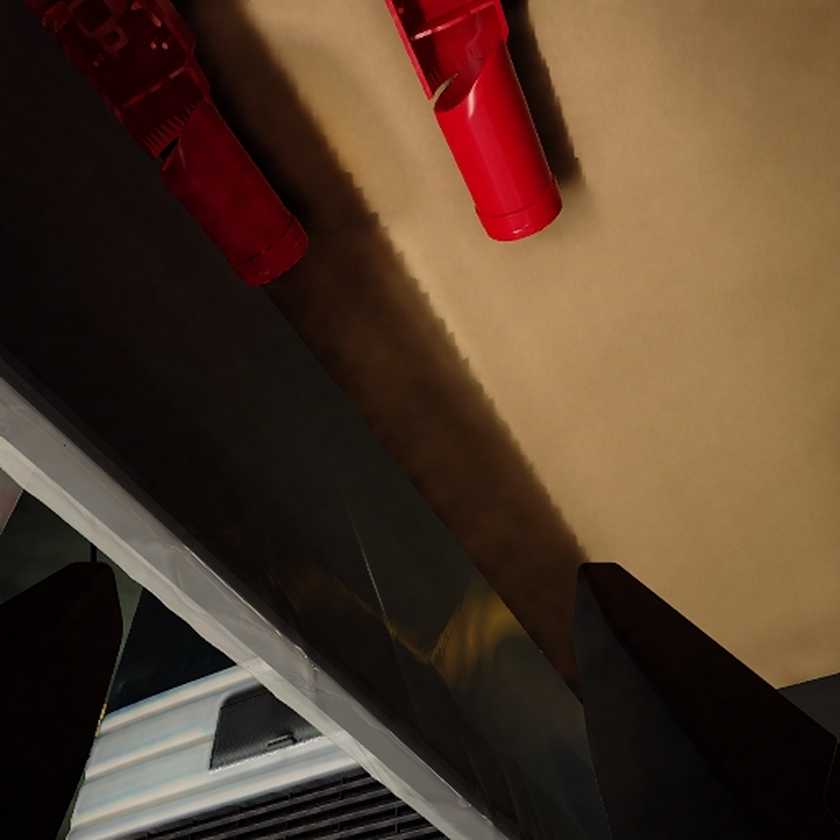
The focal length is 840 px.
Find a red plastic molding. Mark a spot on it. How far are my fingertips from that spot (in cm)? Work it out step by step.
Where the fingertips would meet: pixel (347, 601), depth ≈ 9.6 cm
Red plastic molding: pixel (497, 146), depth ≈ 24.2 cm
Ahead = object depth - fingertip depth = 24.2 - 9.6 = 14.6 cm
Right of the fingertips ≈ 3.1 cm
Down from the fingertips ≈ -10.0 cm
Straight-line distance = sqrt(ahead^2 + right^2 + down^2) = sqrt(14.6^2 + 3.1^2 + (-10.0)^2) = 18.0 cm
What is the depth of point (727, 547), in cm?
40.0
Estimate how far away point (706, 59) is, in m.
0.25
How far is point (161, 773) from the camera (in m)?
0.84
